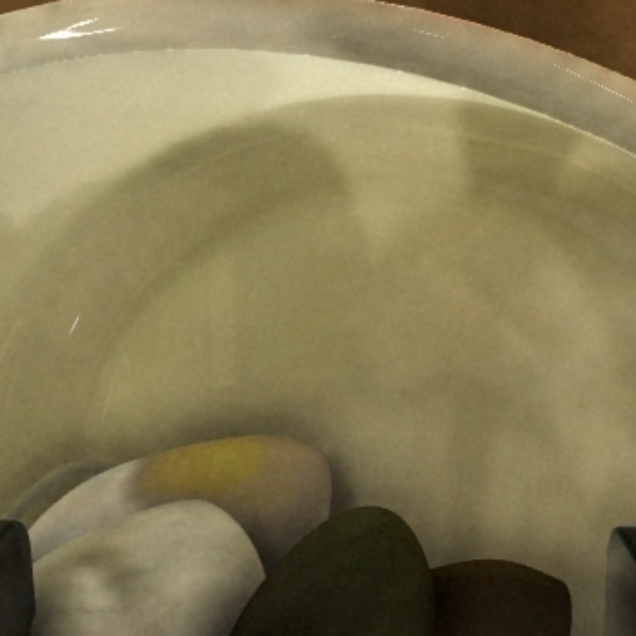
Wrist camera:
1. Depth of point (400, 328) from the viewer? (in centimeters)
Close to 11.5 cm.
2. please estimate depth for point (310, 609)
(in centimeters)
That's 8.5 cm.
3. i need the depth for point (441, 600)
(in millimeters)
Maybe 97 mm.
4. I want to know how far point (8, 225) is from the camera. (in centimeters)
The depth is 10.3 cm.
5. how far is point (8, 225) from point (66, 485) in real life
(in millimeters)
~45 mm
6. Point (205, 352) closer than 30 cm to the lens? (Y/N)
Y
